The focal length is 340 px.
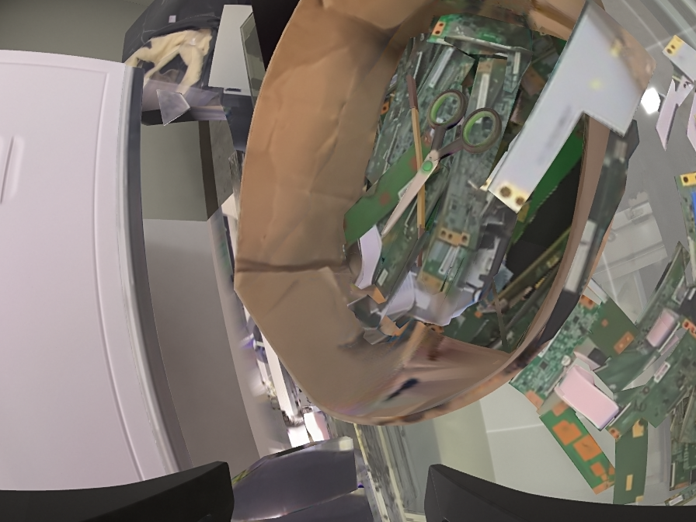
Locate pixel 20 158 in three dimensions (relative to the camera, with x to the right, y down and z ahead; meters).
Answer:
(-0.317, -0.100, 0.204)

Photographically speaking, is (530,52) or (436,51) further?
(436,51)

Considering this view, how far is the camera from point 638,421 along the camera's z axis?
0.203m

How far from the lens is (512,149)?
11.4 cm

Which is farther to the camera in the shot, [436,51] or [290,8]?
[290,8]

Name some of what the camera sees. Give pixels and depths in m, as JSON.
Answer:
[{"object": "circuit board", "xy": [377, 195], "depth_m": 0.324}, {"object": "long thin green board", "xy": [422, 66], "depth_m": 0.285}]

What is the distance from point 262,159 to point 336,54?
0.426 ft

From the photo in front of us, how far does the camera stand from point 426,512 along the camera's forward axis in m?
0.064

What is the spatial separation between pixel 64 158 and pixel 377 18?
347 mm

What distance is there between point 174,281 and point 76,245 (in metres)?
0.614

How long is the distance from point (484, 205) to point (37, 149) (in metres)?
0.423

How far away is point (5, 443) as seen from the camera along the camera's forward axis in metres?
0.134

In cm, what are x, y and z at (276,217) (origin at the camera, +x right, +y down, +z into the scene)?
(-6.8, -4.1, 31.3)

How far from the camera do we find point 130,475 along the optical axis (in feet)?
0.673

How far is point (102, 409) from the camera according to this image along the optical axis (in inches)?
8.34

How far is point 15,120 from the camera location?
0.200m

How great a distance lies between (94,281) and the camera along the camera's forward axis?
0.242 m
